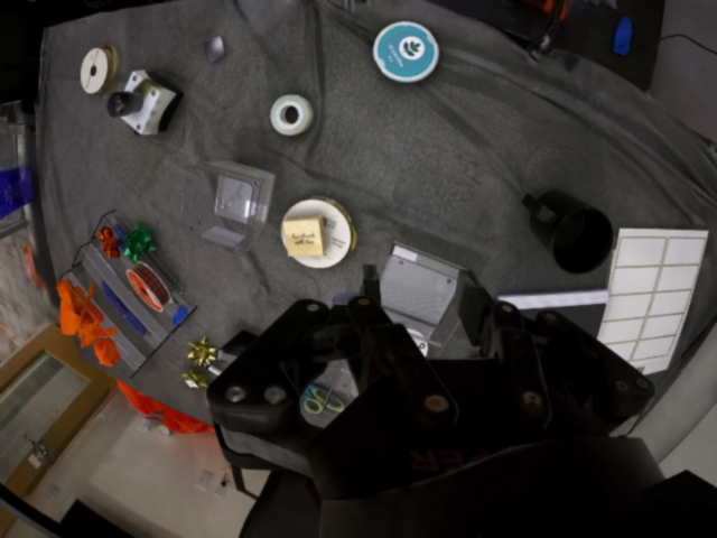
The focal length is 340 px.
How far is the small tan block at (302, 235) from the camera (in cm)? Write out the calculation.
Actual span ≈ 5.5 cm
Edges: (284, 237), (324, 234)
Span in the image = √((324 − 284)² + (237 − 234)²) = 40 px
Depth = focal length × actual span / span in the image = 340 × 5.5 / 40 = 46.8 cm
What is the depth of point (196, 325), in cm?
61.0
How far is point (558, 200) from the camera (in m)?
0.35
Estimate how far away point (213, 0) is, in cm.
34.8
